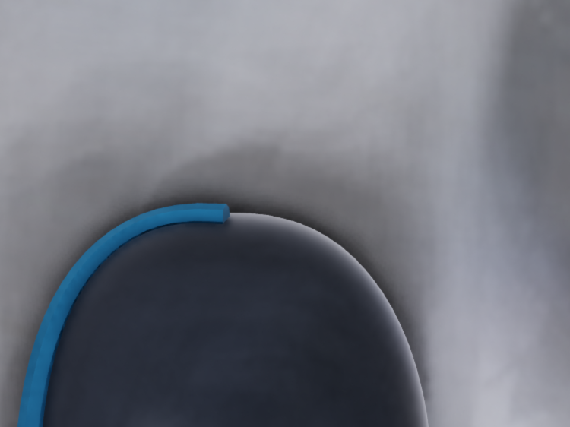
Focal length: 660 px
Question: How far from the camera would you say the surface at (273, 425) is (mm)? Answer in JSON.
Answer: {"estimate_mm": 77}

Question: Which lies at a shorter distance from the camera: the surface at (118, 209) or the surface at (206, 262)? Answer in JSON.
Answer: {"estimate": "surface at (206, 262)"}

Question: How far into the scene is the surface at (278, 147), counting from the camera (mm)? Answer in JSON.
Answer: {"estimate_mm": 107}

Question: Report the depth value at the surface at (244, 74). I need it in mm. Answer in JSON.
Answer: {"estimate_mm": 105}

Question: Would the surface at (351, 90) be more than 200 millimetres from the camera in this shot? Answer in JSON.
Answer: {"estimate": false}

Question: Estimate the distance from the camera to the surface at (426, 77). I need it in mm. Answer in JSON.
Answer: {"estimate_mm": 108}

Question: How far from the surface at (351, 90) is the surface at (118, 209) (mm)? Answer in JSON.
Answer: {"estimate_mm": 42}

